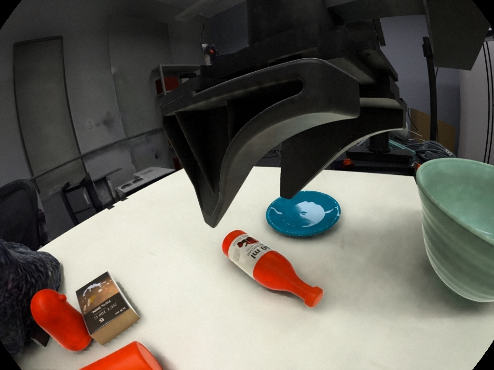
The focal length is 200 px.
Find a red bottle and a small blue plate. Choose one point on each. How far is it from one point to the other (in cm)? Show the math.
Red bottle: at (277, 269), depth ≈ 14.7 cm
Small blue plate: at (318, 207), depth ≈ 26.1 cm
Gap in the image plane ≈ 8.1 cm
Depth gap = 26.1 - 14.7 = 11.4 cm
Straight-line distance = sqrt(gap in the image plane^2 + depth gap^2) = sqrt(8.1^2 + 11.4^2) = 14.0 cm
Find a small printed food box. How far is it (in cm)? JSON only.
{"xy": [112, 313], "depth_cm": 12.1}
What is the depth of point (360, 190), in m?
0.29
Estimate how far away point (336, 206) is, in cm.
24.4
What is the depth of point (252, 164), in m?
0.08
